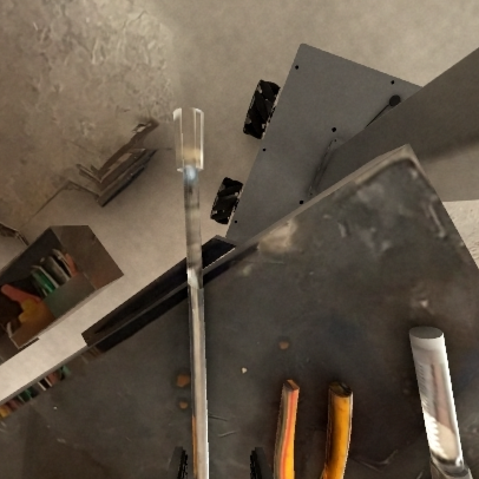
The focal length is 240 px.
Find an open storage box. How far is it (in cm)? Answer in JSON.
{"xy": [48, 271], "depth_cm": 51.4}
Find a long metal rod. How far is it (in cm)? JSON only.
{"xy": [192, 117], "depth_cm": 16.8}
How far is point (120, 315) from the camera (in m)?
0.224
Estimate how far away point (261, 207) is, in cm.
77.2
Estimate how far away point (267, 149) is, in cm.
73.8
